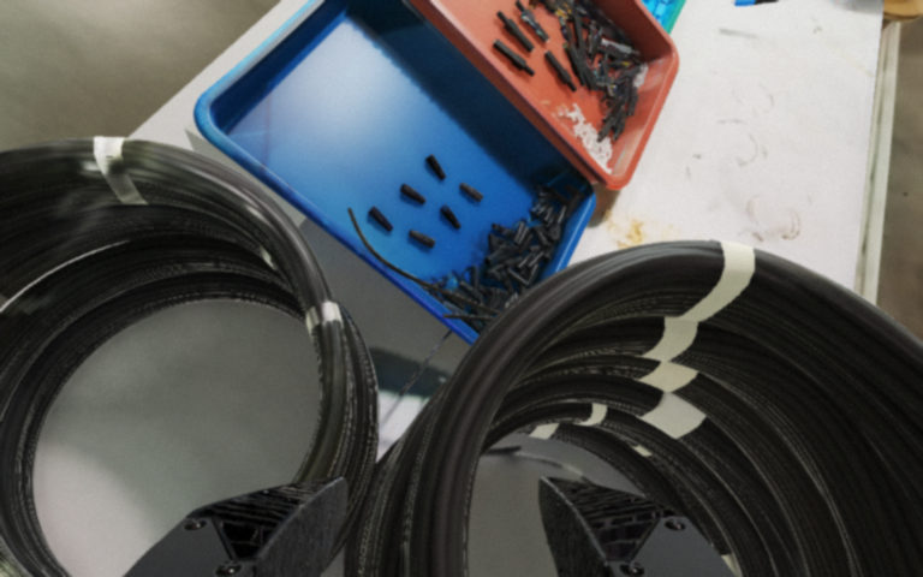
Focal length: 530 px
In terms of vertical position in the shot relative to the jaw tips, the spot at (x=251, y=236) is further up.
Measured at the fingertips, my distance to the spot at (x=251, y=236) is 230 mm.
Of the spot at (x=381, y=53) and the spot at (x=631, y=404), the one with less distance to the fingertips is the spot at (x=631, y=404).
